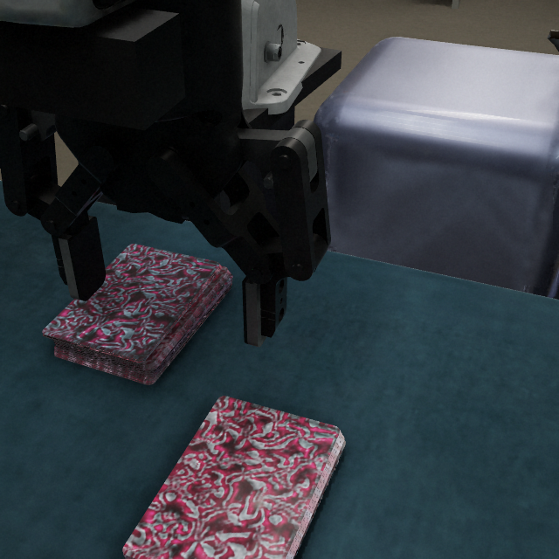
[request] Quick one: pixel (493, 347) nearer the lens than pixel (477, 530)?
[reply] No.
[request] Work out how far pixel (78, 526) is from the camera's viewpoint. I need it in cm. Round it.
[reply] 30 cm.
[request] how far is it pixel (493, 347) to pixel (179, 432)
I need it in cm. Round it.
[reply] 17 cm.
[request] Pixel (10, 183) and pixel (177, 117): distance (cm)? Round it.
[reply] 11 cm.
